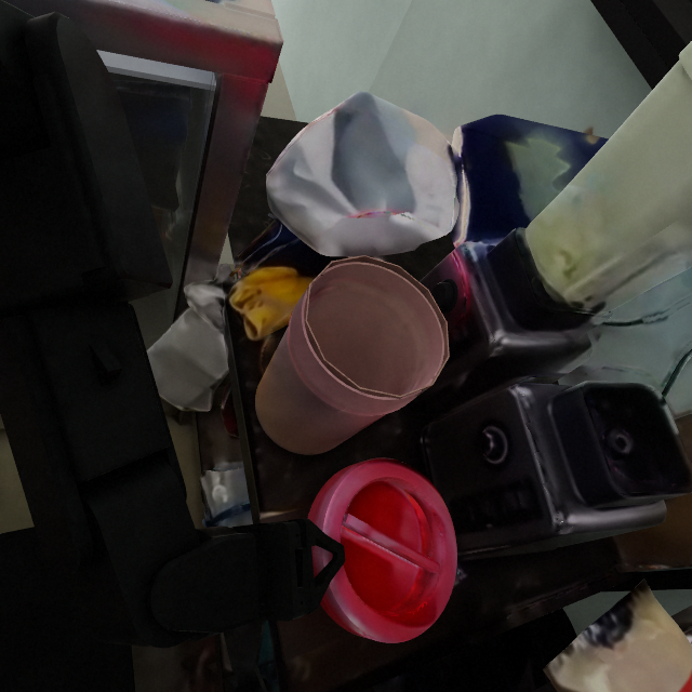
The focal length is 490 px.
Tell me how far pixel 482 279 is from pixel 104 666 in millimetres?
807

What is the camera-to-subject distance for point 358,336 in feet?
2.006

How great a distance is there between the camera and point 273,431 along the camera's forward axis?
23.38 inches

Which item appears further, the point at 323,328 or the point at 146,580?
the point at 323,328

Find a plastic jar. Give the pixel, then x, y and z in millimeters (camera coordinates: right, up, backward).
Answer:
[382,359], at (45, -17, -601)

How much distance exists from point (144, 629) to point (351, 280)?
14.17 inches

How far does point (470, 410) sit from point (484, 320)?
0.116m

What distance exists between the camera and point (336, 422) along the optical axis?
19.64 inches

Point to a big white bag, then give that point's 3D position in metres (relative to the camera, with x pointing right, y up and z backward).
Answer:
[404,193], at (0.077, 0.200, -0.634)

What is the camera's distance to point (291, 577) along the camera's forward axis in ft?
1.134

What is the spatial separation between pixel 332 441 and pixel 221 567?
10.28 inches

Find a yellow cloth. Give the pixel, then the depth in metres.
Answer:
(262,311), 0.681 metres

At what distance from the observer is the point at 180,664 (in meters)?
0.980

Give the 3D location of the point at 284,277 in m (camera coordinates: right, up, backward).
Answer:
(-0.090, 0.102, -0.719)

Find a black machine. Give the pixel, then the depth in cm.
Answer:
[555, 458], 51.3 cm

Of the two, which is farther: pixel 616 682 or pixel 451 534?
pixel 451 534

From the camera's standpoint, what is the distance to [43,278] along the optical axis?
0.264 m

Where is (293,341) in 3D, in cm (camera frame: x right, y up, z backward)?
(-4.9, 0.5, -45.7)

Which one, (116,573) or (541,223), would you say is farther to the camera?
(541,223)

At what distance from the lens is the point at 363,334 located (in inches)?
23.77

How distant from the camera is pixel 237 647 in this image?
14.12 inches
